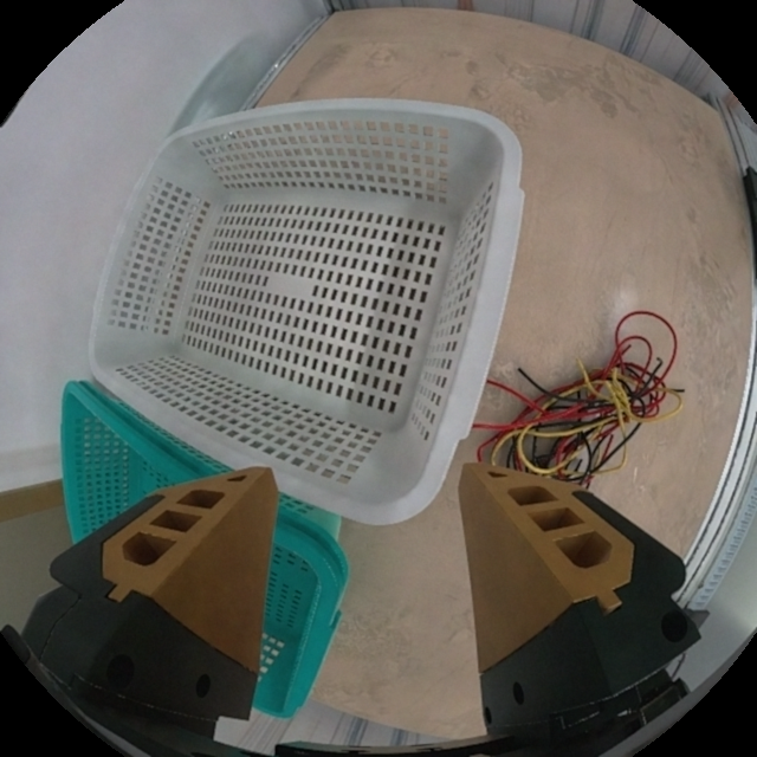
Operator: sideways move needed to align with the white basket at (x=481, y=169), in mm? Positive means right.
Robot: 76
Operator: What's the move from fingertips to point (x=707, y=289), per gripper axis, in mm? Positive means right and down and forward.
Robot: [356, -69, 140]
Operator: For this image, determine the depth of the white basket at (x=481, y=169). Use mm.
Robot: 174
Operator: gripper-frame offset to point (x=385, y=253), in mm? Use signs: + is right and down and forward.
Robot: [12, -50, 210]
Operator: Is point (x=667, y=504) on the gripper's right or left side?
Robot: right
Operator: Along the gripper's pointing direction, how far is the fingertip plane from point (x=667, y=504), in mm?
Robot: 50
